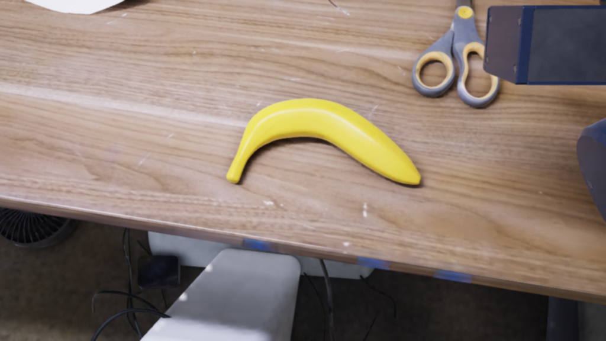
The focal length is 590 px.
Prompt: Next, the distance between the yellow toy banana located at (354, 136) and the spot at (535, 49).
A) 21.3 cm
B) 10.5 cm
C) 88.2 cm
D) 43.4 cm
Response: A

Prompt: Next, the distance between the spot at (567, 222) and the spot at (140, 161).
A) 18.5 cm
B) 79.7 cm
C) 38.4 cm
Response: C

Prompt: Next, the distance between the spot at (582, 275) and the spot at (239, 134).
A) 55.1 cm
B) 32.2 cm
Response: B

